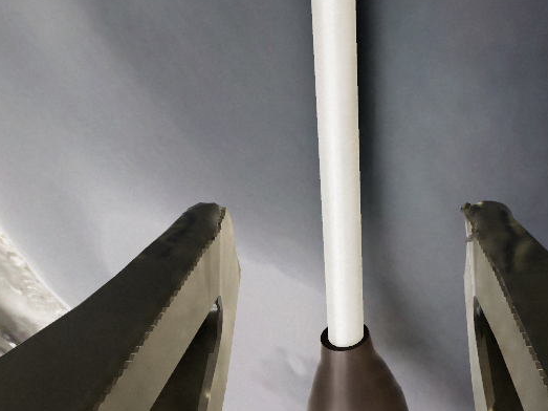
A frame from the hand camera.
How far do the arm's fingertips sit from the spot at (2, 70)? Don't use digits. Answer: fifteen centimetres
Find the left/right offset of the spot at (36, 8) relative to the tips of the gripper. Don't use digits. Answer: left: eight centimetres
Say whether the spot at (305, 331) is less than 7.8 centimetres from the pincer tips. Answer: no
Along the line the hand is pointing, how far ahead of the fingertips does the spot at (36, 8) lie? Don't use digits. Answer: ten centimetres
